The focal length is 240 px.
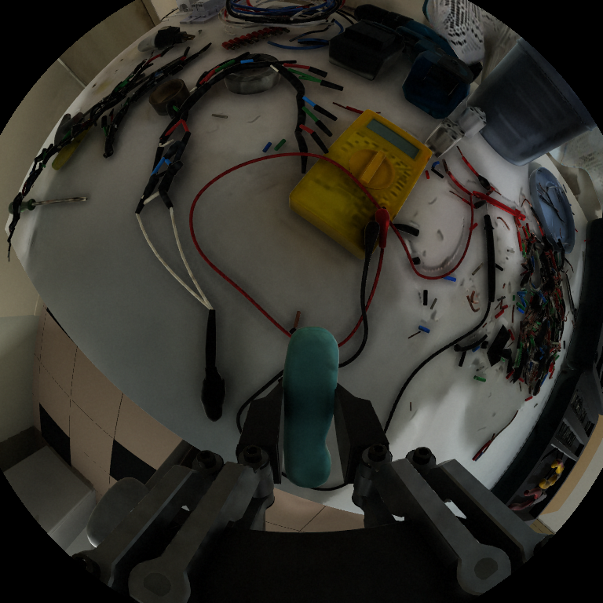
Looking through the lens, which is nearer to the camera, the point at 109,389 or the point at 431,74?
the point at 431,74

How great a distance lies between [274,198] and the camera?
0.187 metres

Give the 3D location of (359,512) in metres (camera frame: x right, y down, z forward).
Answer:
(0.069, 0.248, 0.195)

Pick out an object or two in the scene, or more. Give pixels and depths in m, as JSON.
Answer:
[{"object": "blue canister lid", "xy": [550, 221], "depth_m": 0.196}, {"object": "yellow multimeter", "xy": [370, 135], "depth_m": 0.163}, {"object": "black drill battery", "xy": [358, 44], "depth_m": 0.146}, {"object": "teal handle", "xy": [322, 356], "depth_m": 0.103}, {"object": "blue plastic canister", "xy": [520, 148], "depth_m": 0.156}, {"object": "black taped cable", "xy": [213, 379], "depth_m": 0.167}]

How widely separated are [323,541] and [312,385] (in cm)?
7.4

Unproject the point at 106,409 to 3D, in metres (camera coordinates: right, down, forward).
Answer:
(-1.232, 0.681, 1.028)

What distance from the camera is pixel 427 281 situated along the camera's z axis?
0.192 m

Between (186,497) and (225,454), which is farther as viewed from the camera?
(225,454)

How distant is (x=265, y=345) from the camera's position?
18.8cm

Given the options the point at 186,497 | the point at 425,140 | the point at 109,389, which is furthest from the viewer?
the point at 109,389

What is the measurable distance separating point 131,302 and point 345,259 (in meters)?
0.199

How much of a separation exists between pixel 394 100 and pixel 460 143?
0.304ft

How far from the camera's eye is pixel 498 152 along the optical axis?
190 mm

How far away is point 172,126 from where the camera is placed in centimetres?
16.9

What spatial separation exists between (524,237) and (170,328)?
0.408 meters

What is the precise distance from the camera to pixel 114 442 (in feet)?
3.383

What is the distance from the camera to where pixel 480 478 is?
0.202m

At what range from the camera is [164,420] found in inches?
7.33
